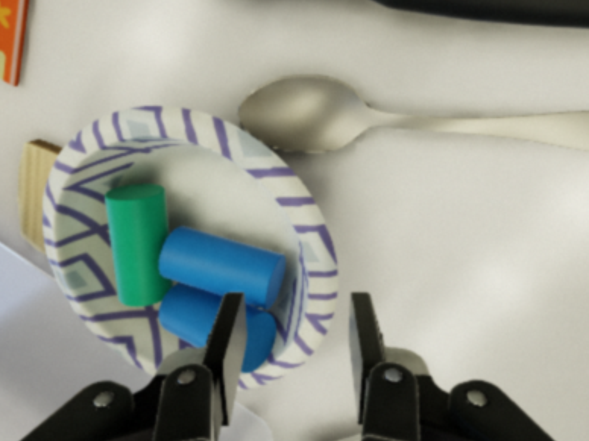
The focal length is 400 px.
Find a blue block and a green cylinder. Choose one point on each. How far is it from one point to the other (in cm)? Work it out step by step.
Blue block: at (190, 252), depth ≈ 19.7 cm
Green cylinder: at (135, 214), depth ≈ 19.2 cm
Difference in the image plane ≈ 3.1 cm
Depth difference = 19.7 - 19.2 = 0.5 cm
Distance = √(difference in the image plane² + depth difference²) = √(3.1² + 0.5²) = 3.1 cm
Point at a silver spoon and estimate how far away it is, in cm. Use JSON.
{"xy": [266, 112], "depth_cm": 18.2}
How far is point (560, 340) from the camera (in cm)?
19.7
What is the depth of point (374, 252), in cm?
20.5
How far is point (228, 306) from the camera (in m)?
0.131
